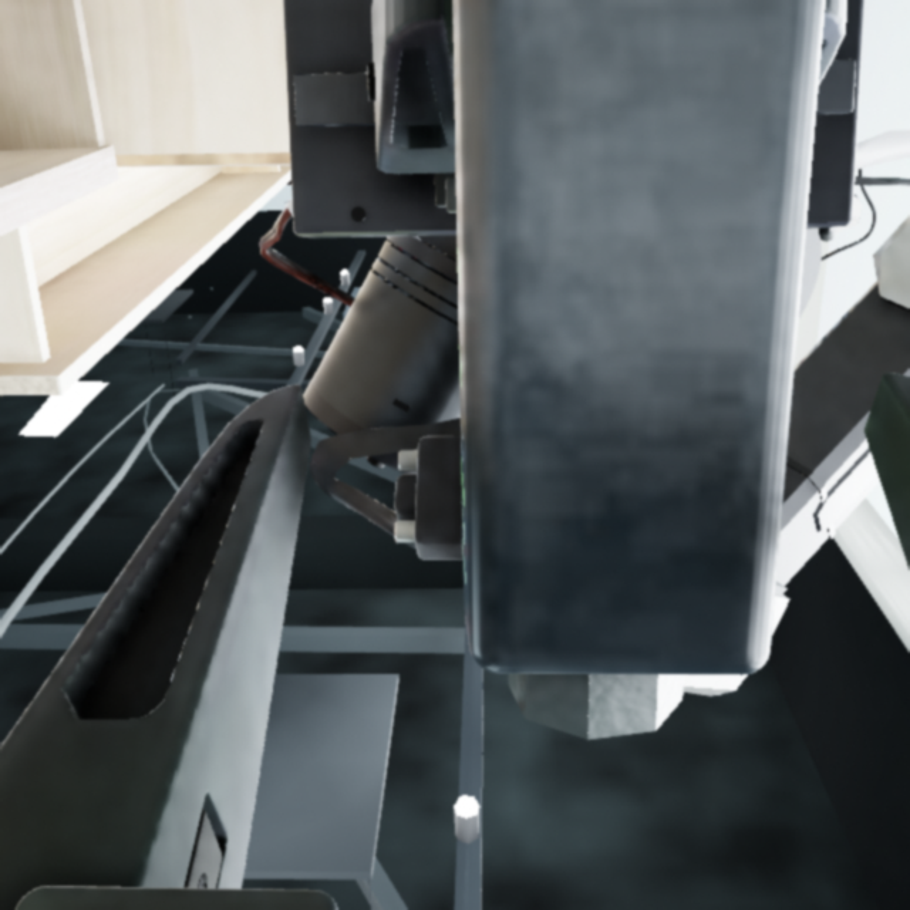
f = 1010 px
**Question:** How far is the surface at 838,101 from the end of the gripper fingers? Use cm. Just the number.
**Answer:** 9.8

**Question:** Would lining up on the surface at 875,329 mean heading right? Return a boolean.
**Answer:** true

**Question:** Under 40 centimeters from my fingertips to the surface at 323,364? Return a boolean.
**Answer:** true

